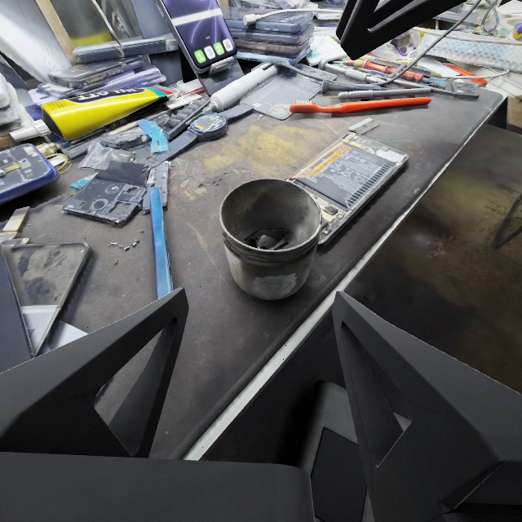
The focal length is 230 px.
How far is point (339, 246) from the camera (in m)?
0.19
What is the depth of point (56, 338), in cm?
14.7
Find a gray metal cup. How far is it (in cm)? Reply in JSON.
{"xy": [272, 202], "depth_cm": 16.0}
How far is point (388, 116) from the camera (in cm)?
30.0
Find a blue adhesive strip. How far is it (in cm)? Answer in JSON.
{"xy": [155, 131], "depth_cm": 27.0}
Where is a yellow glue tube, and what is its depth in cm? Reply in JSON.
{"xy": [90, 116], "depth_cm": 25.4}
